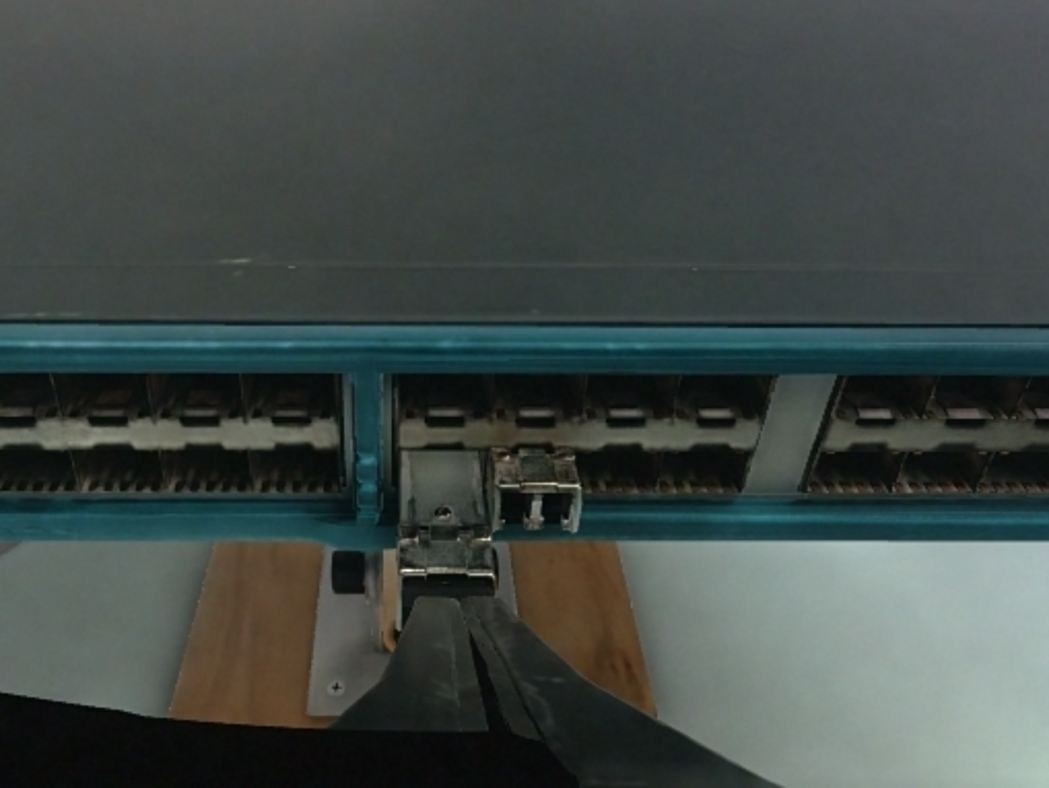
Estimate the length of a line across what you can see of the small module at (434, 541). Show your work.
Actual size: about 1.4 cm
Edge pixels: (396, 541), (492, 541)
Size in the image = 492 - 396 = 96 px
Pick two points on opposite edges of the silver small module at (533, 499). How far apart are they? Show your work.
Actual size: about 1.3 cm
Edge pixels: (533, 448), (533, 530)
Size in the image = 530 - 448 = 82 px
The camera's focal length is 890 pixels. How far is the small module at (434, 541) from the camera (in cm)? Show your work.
Distance from the camera = focal length * actual size / size in the image = 890 * 1.4 / 96 = 13.0 cm
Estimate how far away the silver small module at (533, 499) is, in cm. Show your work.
Distance from the camera = focal length * actual size / size in the image = 890 * 1.3 / 82 = 14.1 cm
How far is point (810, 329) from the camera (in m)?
0.13
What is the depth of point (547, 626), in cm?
44.0
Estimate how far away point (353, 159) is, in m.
0.18
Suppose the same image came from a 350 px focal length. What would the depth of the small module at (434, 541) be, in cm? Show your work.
Distance from the camera = focal length * actual size / size in the image = 350 * 1.4 / 96 = 5.1 cm
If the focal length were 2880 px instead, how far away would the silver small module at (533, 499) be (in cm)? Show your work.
Distance from the camera = focal length * actual size / size in the image = 2880 * 1.3 / 82 = 45.7 cm
